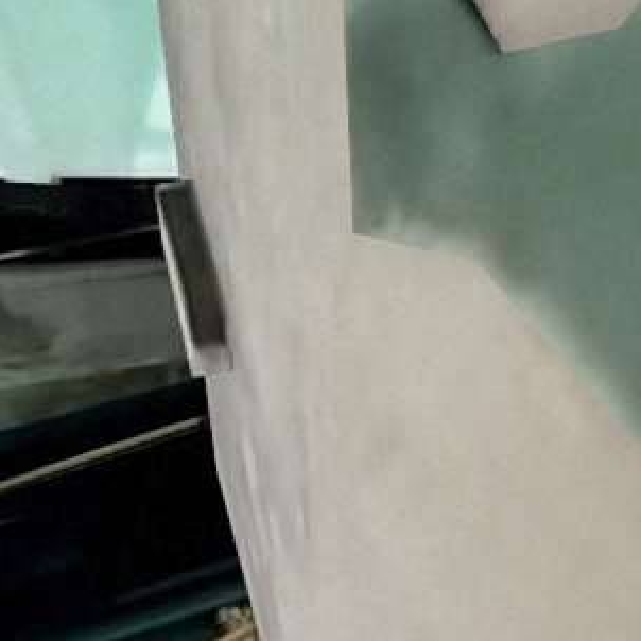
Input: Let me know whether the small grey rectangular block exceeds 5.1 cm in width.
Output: No.
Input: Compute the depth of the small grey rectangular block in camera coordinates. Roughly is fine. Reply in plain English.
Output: Depth: 73 cm.
